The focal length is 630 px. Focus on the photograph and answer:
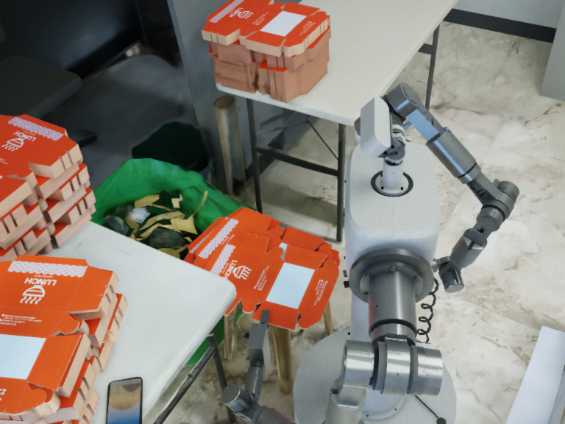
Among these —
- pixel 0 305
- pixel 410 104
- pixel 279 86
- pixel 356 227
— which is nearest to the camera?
pixel 356 227

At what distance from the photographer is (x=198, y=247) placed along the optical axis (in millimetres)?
2150

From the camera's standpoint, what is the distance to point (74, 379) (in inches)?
54.54

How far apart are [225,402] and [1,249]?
0.734 m

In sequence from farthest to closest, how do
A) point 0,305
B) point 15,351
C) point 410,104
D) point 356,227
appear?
point 410,104, point 0,305, point 15,351, point 356,227

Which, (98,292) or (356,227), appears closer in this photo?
(356,227)

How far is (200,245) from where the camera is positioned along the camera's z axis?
2.158 metres

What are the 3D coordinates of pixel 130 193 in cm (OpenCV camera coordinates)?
(-65.2, -8.1, 272.0)

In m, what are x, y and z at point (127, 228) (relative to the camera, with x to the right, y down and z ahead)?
(-0.636, 0.068, 2.601)

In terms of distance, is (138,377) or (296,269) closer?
(138,377)

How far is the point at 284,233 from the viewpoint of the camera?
218.0 cm

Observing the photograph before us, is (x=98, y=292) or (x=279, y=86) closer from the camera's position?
(x=98, y=292)

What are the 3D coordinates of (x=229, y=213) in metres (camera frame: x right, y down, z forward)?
(-0.218, 0.005, 2.594)

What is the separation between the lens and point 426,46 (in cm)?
322.8

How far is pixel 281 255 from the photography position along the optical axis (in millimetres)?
2102

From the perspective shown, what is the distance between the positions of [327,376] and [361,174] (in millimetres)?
882

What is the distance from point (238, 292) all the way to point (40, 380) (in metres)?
0.753

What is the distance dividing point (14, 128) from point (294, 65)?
97.3cm

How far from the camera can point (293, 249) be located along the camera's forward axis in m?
2.115

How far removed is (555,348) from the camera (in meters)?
2.387

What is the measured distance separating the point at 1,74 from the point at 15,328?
1901 mm

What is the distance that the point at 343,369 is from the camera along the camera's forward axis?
1158 millimetres

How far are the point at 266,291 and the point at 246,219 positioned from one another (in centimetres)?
34.0
